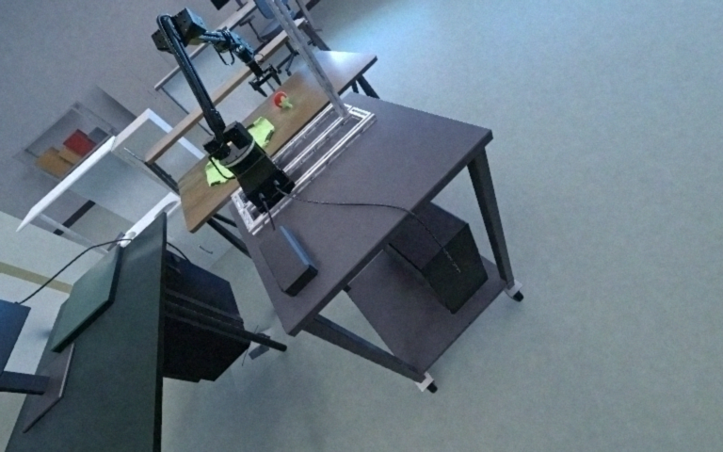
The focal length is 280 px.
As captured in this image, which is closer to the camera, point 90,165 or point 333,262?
point 333,262

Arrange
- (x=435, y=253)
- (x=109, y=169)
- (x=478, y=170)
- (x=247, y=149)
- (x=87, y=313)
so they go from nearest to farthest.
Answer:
(x=478, y=170) < (x=247, y=149) < (x=435, y=253) < (x=87, y=313) < (x=109, y=169)

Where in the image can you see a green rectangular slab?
(88, 297)

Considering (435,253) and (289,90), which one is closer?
(435,253)

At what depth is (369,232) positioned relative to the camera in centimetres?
47.3

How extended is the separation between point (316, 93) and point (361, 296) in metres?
0.759

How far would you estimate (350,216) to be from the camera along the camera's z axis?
51.7 centimetres

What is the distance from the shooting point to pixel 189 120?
107.6 cm

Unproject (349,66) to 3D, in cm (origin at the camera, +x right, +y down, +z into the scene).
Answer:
(-4.0, -53.8, 95.5)

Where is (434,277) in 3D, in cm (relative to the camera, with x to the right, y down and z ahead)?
(18.7, 13.1, 72.6)

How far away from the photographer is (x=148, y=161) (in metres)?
1.038

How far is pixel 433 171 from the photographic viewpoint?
479 millimetres

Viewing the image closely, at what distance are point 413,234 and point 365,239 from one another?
31.3cm

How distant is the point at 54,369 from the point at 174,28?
1134 millimetres

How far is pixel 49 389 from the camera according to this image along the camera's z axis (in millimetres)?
878

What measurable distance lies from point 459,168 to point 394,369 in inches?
21.83

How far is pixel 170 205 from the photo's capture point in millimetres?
1770

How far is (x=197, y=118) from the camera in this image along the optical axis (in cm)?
104.7
